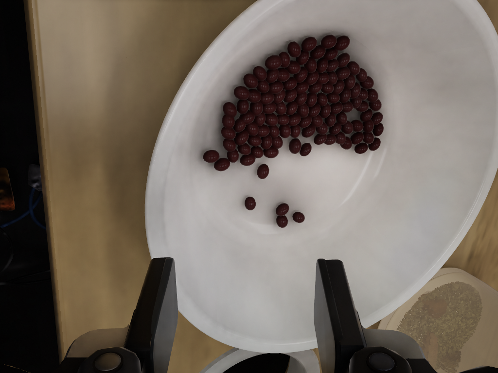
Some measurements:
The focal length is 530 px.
Input: Compute the distance between the fingertips and the red beans at (x=258, y=151). No need to be exact. Answer in a sentence.
Output: Distance from the claw tips to the red beans at (x=258, y=151) is estimated at 0.08 metres.
Input: Compute the distance between the fingertips and pixel (x=31, y=55). No need to be exact. Answer in a sentence.
Output: Distance from the claw tips to pixel (x=31, y=55) is estimated at 0.11 metres.
Input: Compute the distance between the fingertips and pixel (x=442, y=256). No need to be exact. Answer in a sentence.
Output: Distance from the claw tips to pixel (x=442, y=256) is estimated at 0.13 metres.
